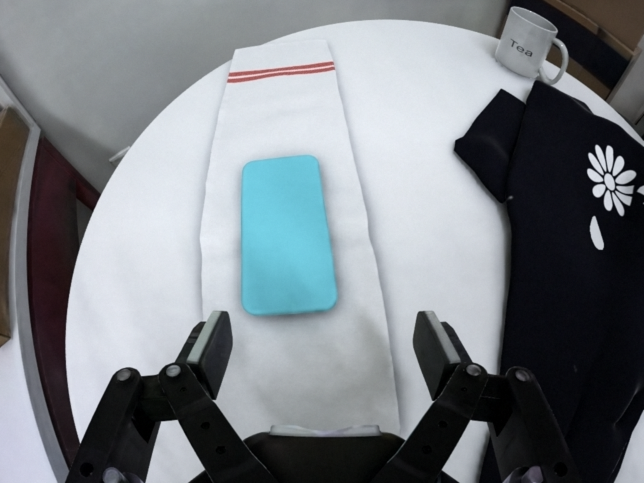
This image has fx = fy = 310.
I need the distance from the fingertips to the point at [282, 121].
230 mm.
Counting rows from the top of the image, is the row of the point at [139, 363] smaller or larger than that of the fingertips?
Larger.
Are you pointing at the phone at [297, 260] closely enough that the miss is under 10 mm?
No.
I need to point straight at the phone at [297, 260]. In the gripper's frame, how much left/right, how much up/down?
Left by 19 mm; down by 10 mm.
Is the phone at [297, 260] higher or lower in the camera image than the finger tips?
Higher.
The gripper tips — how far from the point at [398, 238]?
126 mm.
